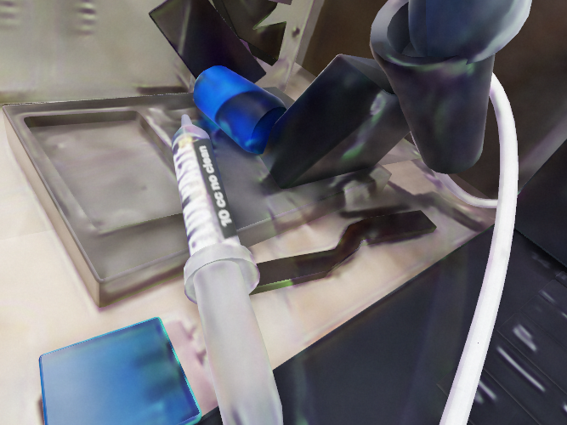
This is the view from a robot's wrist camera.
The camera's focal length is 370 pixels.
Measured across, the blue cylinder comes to 2.6 cm.
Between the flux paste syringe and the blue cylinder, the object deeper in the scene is the blue cylinder.
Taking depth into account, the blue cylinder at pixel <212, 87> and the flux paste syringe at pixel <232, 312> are 11.8 cm apart.
